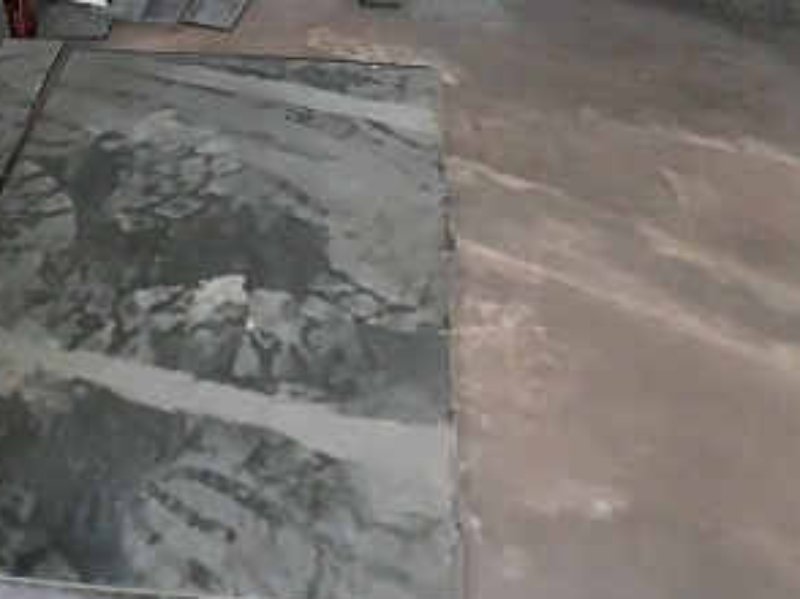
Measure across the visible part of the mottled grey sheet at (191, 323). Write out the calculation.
Real span ≈ 28.1 cm
Edges: (21, 313), (451, 340)
Span in the image = sqrt((451 - 21)^2 + (340 - 313)^2) = 431 px
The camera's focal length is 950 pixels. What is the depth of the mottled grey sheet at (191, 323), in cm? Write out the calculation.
Depth = focal length * real span / span in the image = 950 * 28.1 / 431 = 61.9 cm
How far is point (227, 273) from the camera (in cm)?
63.7
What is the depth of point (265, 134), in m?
0.738
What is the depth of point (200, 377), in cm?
57.8
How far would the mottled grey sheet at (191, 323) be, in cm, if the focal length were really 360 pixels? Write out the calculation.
Depth = focal length * real span / span in the image = 360 * 28.1 / 431 = 23.5 cm
